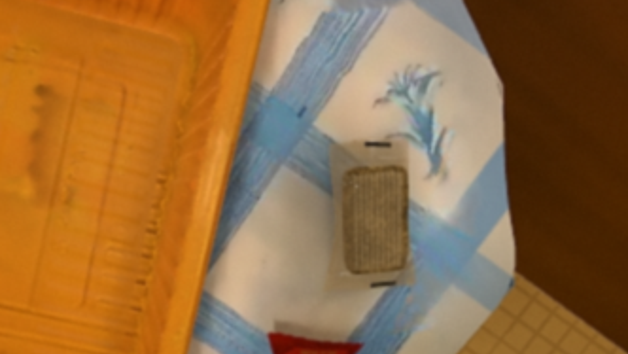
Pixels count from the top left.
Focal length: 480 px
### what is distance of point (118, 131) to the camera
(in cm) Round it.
Approximately 26 cm.

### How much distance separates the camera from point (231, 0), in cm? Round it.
Roughly 21 cm from the viewpoint.

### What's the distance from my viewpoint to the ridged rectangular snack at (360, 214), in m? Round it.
Estimated at 0.26 m.

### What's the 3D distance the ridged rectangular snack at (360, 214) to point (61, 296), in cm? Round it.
Straight line: 17 cm.

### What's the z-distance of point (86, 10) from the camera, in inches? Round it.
Looks like 10 in.

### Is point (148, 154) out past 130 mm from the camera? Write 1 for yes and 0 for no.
1

